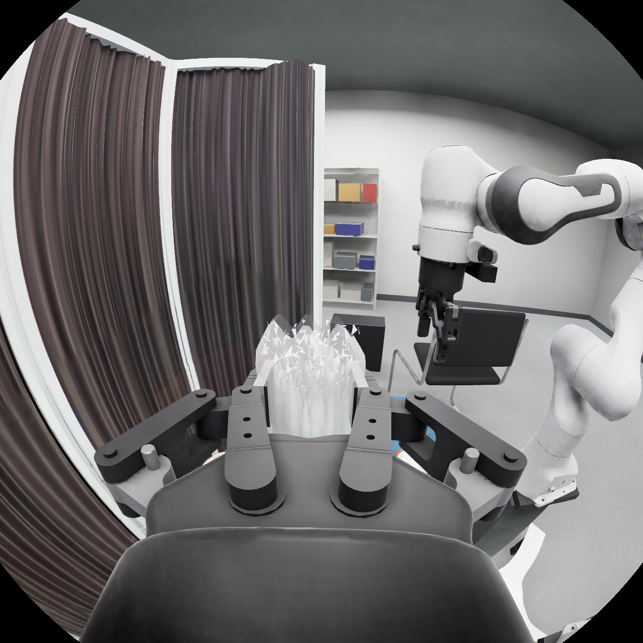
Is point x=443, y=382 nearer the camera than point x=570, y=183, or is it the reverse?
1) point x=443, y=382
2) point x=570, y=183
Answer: 2) point x=570, y=183
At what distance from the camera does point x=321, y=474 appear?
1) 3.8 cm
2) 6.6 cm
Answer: 2) 6.6 cm
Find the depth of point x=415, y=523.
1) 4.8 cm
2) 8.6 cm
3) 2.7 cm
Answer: 1) 4.8 cm
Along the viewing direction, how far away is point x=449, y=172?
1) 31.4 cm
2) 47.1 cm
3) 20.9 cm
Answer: 1) 31.4 cm
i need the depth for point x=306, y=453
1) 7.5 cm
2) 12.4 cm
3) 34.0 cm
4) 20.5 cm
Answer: 1) 7.5 cm
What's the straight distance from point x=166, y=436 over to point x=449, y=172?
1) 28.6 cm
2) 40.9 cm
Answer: 2) 40.9 cm
